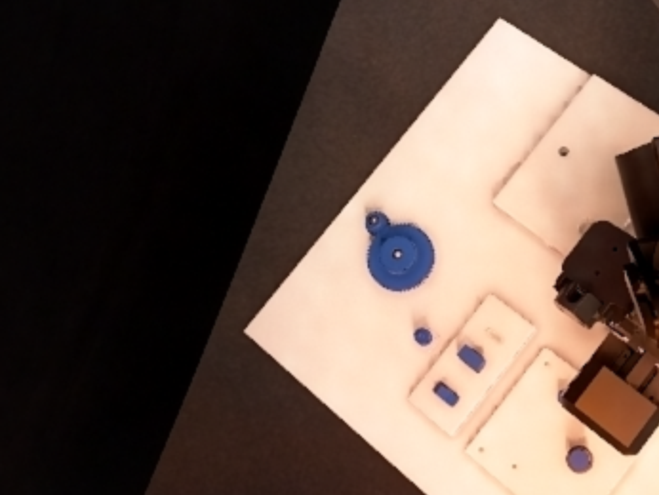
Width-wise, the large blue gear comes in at 0.063 m.
